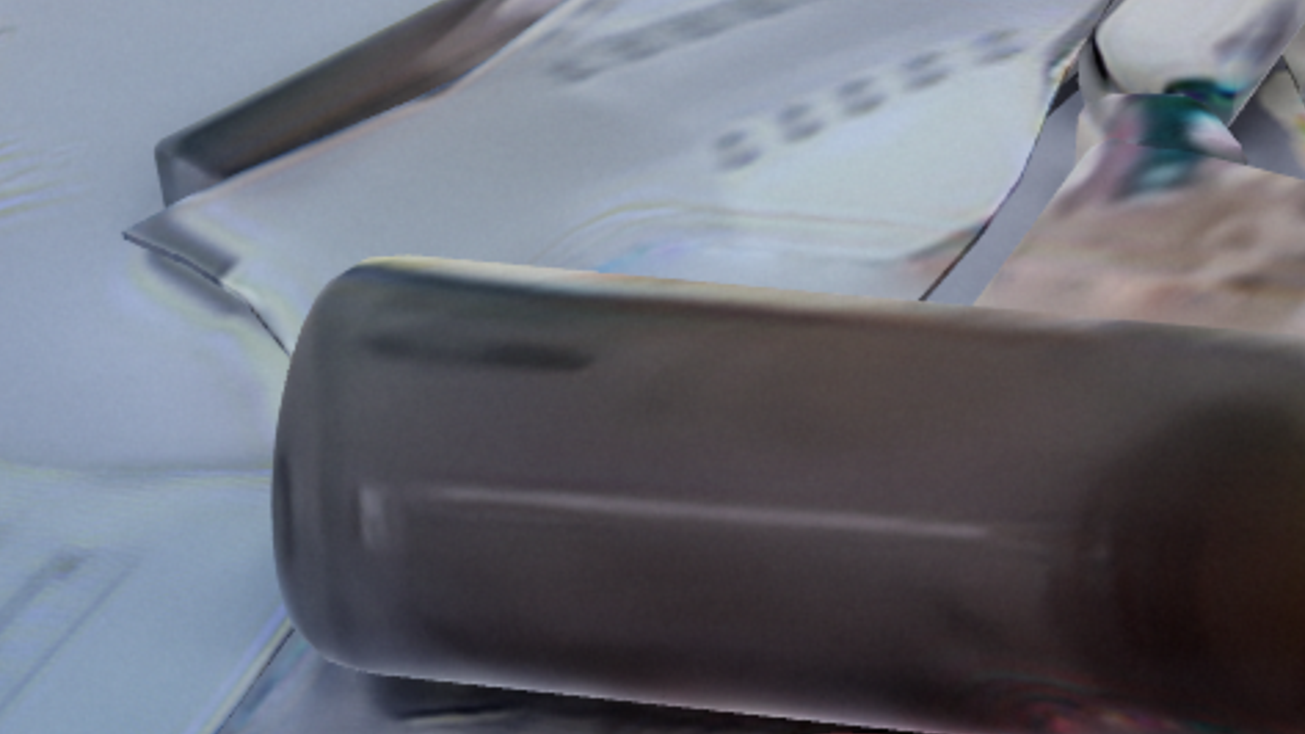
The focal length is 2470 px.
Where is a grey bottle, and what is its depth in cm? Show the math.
Location: (771, 448)
Opposite edges: (825, 722), (863, 295)
Apparent size = √((863 − 825)² + (722 − 295)²) = 429 px
Actual size ≈ 6.9 cm
Distance = focal length × actual size / apparent size = 2470 × 6.9 / 429 = 39.7 cm
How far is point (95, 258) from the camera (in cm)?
52.5
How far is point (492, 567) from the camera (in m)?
0.383
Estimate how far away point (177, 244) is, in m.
0.486
